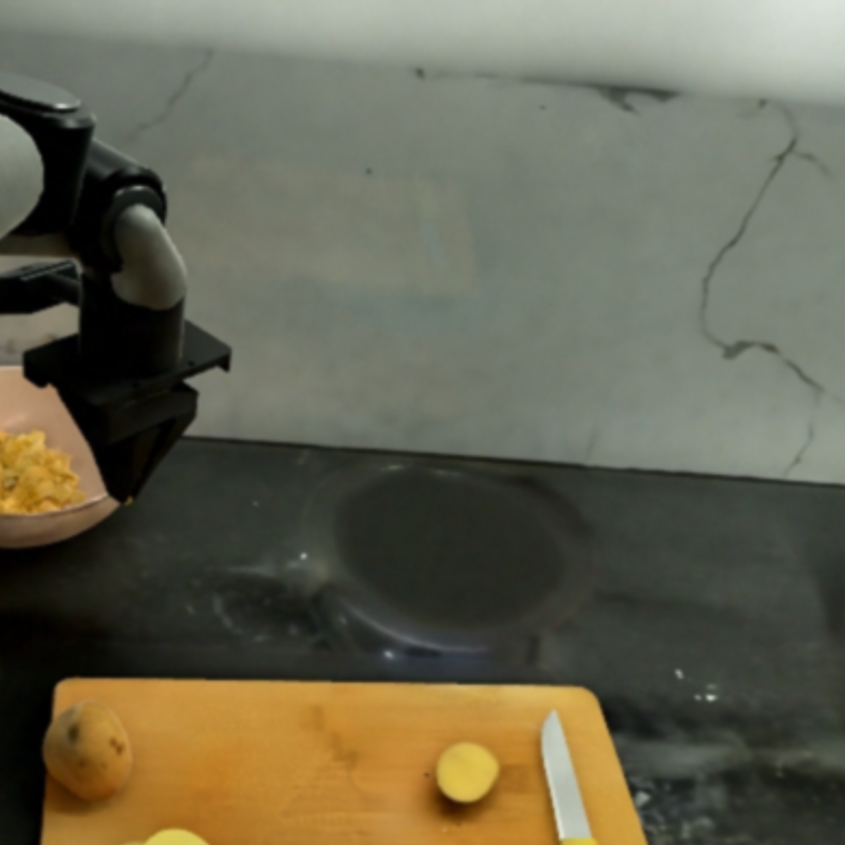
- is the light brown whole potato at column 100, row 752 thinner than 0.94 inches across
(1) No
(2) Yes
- (1) No
